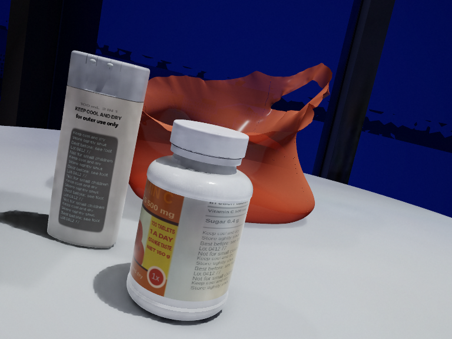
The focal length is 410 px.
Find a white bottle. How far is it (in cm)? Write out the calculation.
Pixel: (93, 193)
Edge pixels: (55, 162), (129, 176)
Apparent size = √((129 − 55)² + (176 − 162)²) = 75 px
True size ≈ 4.5 cm
Depth = focal length × true size / apparent size = 410 × 4.5 / 75 = 24.6 cm
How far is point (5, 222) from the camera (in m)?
0.269
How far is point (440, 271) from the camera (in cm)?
36.5
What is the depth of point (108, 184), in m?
0.250
